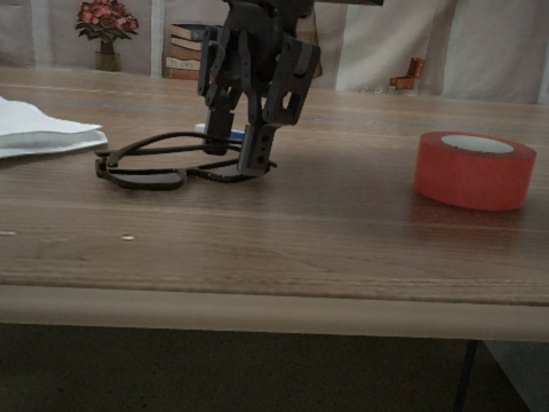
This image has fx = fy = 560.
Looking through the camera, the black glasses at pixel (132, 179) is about 41.6 centimetres away.
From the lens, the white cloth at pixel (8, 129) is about 48.7 centimetres away.
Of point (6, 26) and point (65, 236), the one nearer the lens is point (65, 236).
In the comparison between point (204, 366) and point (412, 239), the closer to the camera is point (412, 239).
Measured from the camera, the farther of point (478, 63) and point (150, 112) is point (478, 63).
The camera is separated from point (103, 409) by 140.8 centimetres.
